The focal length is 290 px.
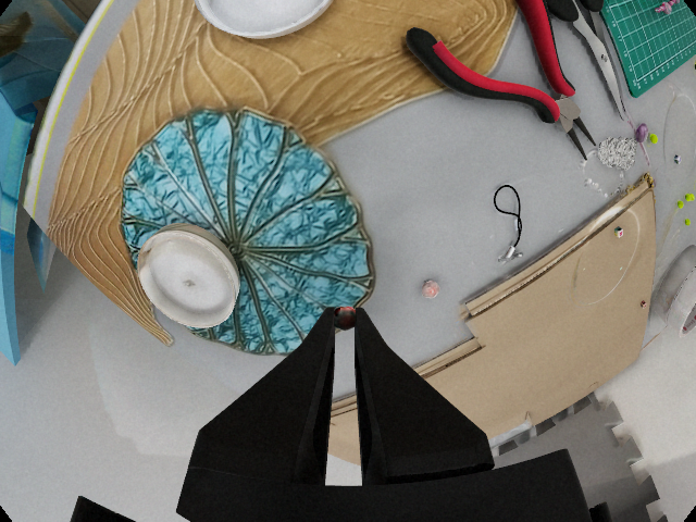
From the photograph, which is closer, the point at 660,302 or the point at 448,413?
the point at 448,413

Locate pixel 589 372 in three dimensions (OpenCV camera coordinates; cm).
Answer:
(27.3, 12.6, 23.4)

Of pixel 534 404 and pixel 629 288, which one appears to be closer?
pixel 629 288

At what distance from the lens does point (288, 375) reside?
0.063 m

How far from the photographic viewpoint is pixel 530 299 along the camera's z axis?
0.565 feet

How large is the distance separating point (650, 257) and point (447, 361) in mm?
208

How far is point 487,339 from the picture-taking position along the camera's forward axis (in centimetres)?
19.1

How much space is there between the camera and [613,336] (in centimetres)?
20.4

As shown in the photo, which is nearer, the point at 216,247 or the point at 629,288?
the point at 216,247

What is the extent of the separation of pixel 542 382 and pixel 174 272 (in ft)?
1.088

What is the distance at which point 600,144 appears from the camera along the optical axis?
12.0 centimetres

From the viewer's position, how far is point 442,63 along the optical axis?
0.097 metres

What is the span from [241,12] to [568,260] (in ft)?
0.763

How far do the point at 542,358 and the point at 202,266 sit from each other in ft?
0.902

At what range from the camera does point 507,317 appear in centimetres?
18.0

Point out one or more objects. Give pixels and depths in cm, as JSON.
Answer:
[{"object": "shallow oval container", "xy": [207, 285], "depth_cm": 16.9}, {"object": "black phone strap cord", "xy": [505, 258], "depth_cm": 16.0}, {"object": "flat brown cardboard sheets", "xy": [512, 370], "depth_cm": 21.4}, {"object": "black handled scissors", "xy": [601, 52], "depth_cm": 8.8}]

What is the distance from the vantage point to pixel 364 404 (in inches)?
3.64

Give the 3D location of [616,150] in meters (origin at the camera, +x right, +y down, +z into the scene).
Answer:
(0.168, -0.069, 0.120)
